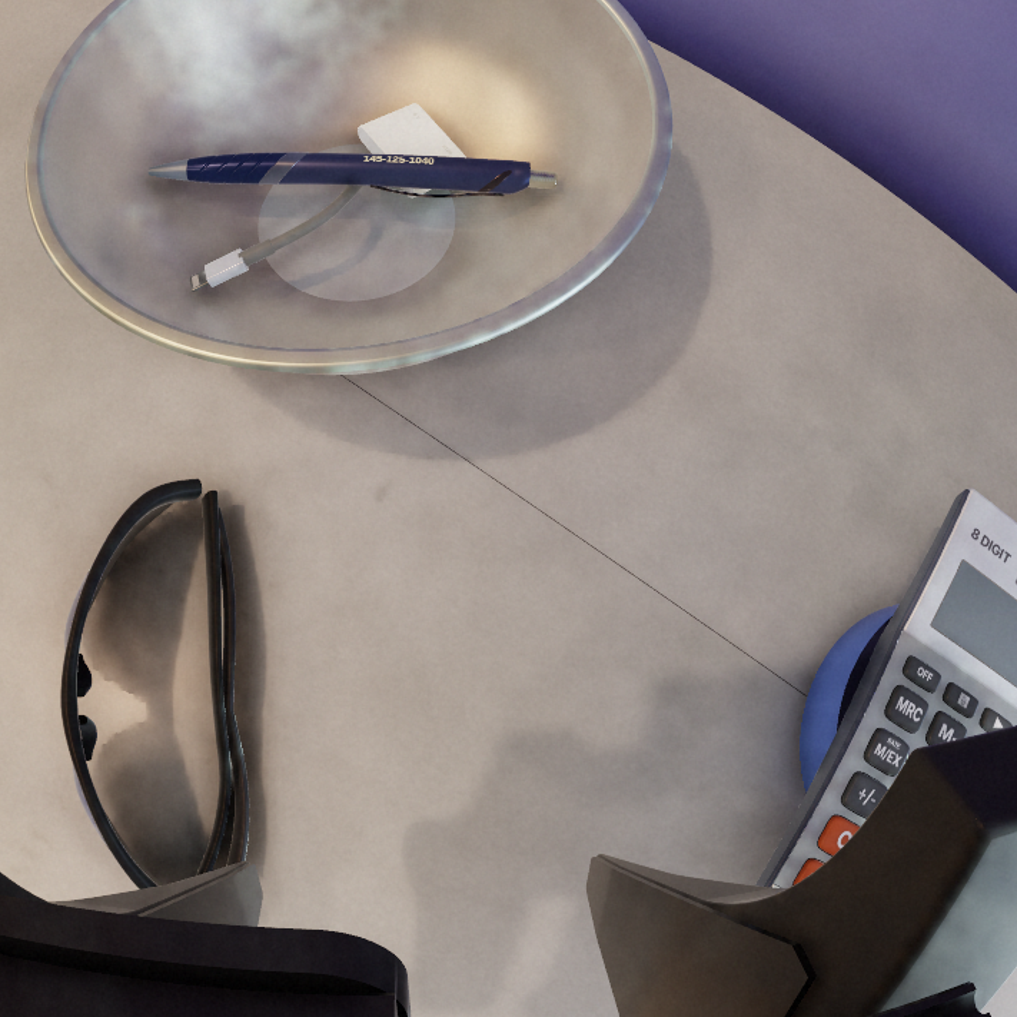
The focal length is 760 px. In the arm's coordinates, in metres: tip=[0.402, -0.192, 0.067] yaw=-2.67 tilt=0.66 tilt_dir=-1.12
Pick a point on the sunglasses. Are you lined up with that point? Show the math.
Sunglasses: at (79, 751)
Spot straight below the gripper: (422, 824)
Offset right in the image ≈ -0.092 m
Offset up in the image ≈ 0.024 m
Image right, in the arm's axes = (cos(yaw), sin(yaw)) = (cos(-2.67), sin(-2.67)) = (-0.891, -0.454)
Image up, in the arm's axes = (-sin(yaw), cos(yaw)) = (0.454, -0.891)
Move = offset right × image right + offset up × image up = -0.092 × (-0.891, -0.454) + 0.024 × (0.454, -0.891) = (0.093, 0.020) m
Target = tip + move = (0.402, -0.192) + (0.093, 0.020) = (0.495, -0.172) m
Length of the move = √(0.093² + 0.020²) = 0.095 m
Lined up (within 0.02 m)? 0.095 ≥ 0.02, so no
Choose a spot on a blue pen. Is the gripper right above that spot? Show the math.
Blue pen: at (316, 165)
Spot straight below the gripper: (422, 824)
Offset right in the image ≈ -0.031 m
Offset up in the image ≈ 0.211 m
Image right, in the arm's axes = (cos(yaw), sin(yaw)) = (cos(-2.67), sin(-2.67)) = (-0.891, -0.454)
Image up, in the arm's axes = (-sin(yaw), cos(yaw)) = (0.454, -0.891)
Move = offset right × image right + offset up × image up = -0.031 × (-0.891, -0.454) + 0.211 × (0.454, -0.891) = (0.123, -0.174) m
Target = tip + move = (0.402, -0.192) + (0.123, -0.174) = (0.525, -0.366) m
Length of the move = √(0.123² + (-0.174)²) = 0.213 m
Lined up (within 0.02 m)? 0.213 ≥ 0.02, so no
